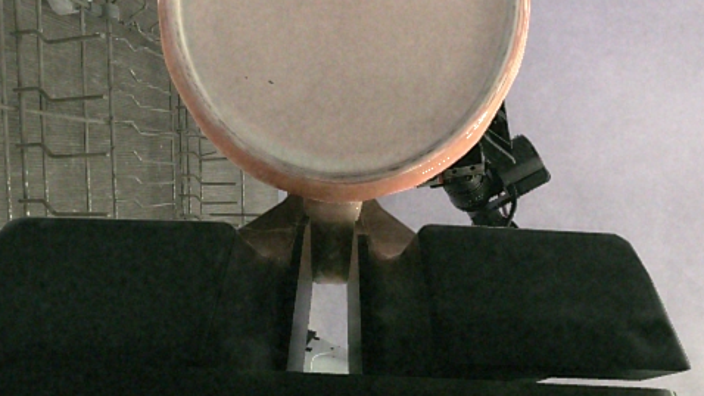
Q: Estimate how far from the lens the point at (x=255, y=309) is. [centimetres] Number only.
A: 4.7
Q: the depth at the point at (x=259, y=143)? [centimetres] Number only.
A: 7.9
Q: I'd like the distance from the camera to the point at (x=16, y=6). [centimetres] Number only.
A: 27.7
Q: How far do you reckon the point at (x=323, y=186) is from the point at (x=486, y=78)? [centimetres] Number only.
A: 4.1
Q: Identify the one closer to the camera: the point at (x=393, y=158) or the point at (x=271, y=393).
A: point at (x=271, y=393)
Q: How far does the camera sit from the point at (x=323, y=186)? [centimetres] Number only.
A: 8.2
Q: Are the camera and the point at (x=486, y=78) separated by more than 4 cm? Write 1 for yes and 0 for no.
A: 1
